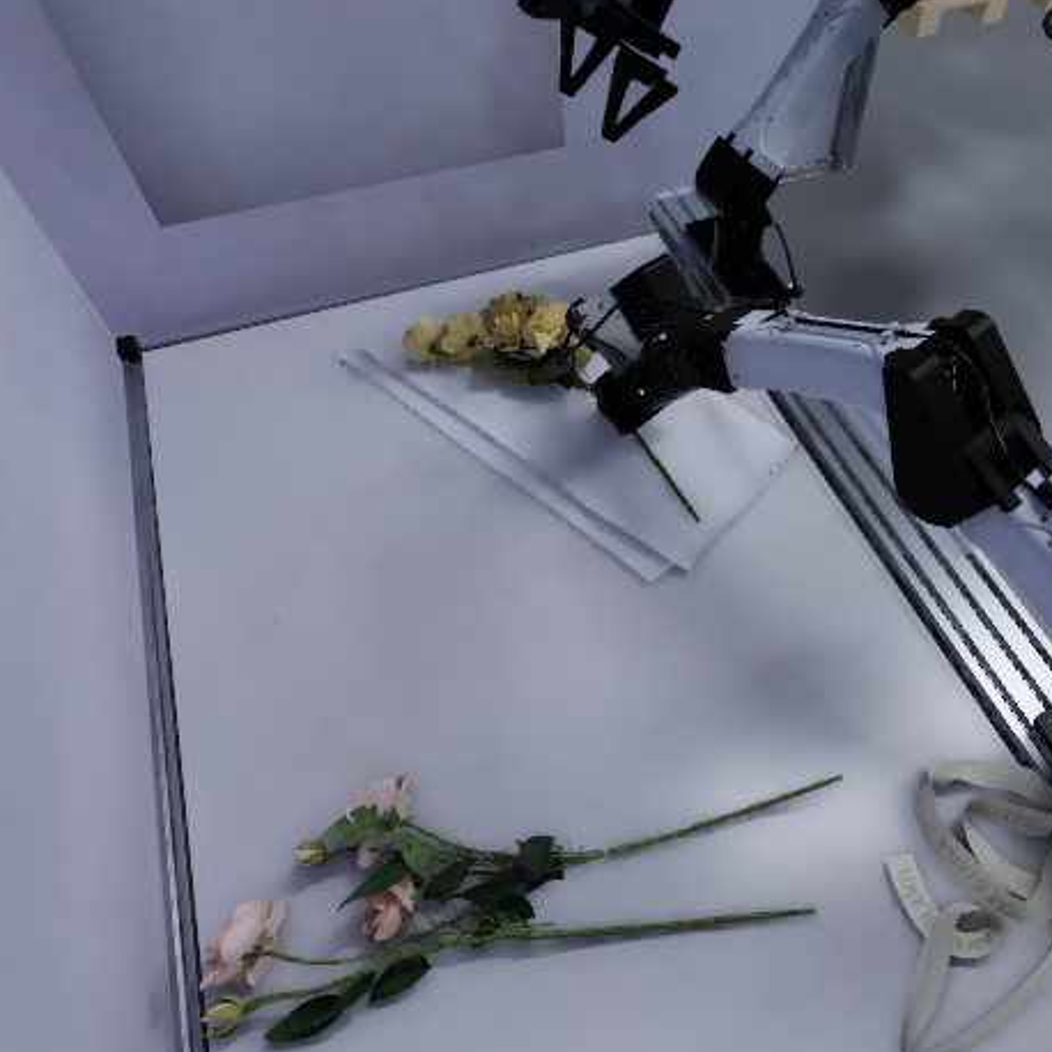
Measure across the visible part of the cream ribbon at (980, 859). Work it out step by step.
Real span ≈ 21.8 cm
Endpoints: (973, 760), (995, 1033)
Span in pixels = √((995 − 973)² + (1033 − 760)²) = 274 px
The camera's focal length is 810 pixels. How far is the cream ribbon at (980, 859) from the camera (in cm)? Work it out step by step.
Distance from the camera = focal length × real span ÷ span in pixels = 810 × 21.8 ÷ 274 = 64.4 cm
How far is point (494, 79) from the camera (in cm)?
94.1
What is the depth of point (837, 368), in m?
0.614
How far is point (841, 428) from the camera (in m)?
0.950
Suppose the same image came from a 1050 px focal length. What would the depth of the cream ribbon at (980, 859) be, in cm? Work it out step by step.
Distance from the camera = focal length × real span ÷ span in pixels = 1050 × 21.8 ÷ 274 = 83.5 cm
